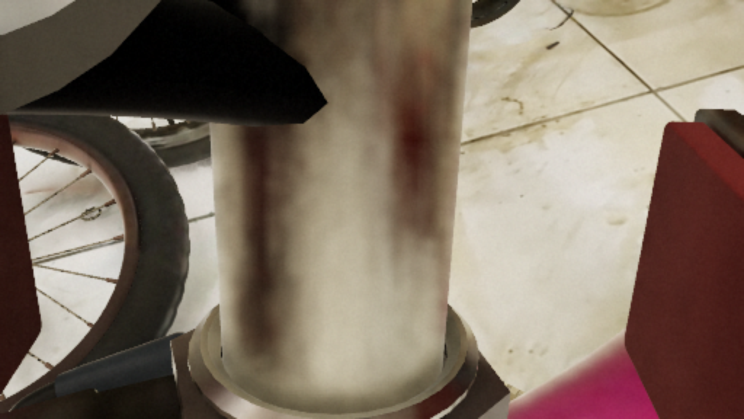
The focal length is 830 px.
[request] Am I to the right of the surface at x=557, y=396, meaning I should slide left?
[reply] no
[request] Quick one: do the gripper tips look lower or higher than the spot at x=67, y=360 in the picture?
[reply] In the picture, the gripper tips appear higher than the spot at x=67, y=360.
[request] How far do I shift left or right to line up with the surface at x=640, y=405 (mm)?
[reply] The lateral shift required before the jaws line up with the surface at x=640, y=405 is 52 mm right.
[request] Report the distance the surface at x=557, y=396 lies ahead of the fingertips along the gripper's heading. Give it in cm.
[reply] The gripper's remaining advance to be level with the surface at x=557, y=396 is 5.3 cm.
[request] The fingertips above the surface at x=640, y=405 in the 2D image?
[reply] Yes.
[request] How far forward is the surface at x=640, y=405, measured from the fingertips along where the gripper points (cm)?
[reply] Moving straight along its axis, the tool tip reaches the level of the surface at x=640, y=405 after 5.4 cm.
